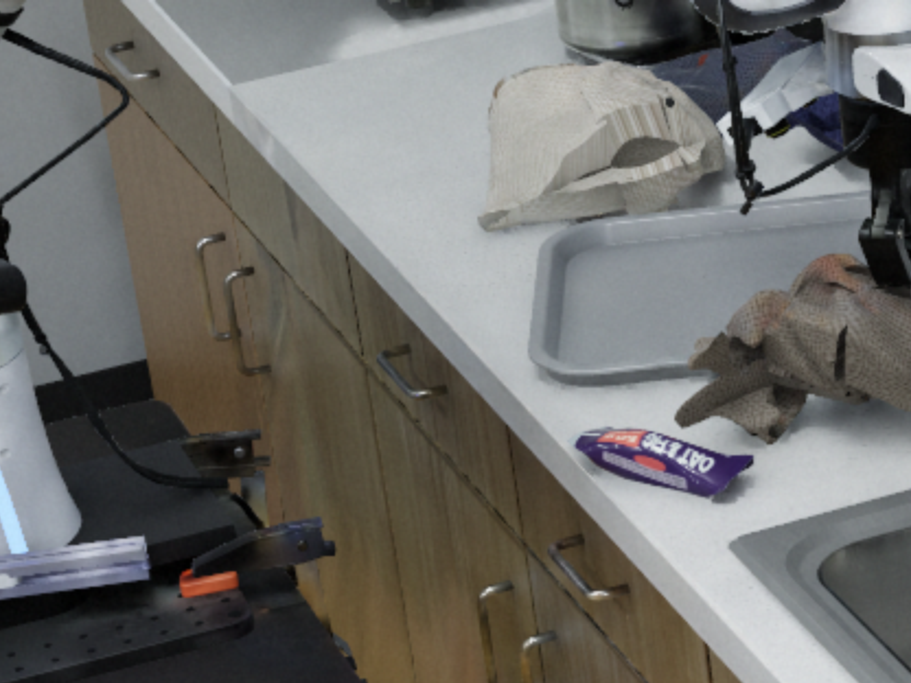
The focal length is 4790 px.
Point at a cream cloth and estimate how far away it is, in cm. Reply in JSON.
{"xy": [546, 112], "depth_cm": 382.8}
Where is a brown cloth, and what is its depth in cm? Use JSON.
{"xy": [863, 329], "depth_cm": 330.5}
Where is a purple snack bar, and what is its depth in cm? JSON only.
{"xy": [642, 449], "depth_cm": 334.9}
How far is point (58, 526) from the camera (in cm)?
334.8
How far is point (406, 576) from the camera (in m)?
4.174
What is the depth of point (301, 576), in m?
3.355
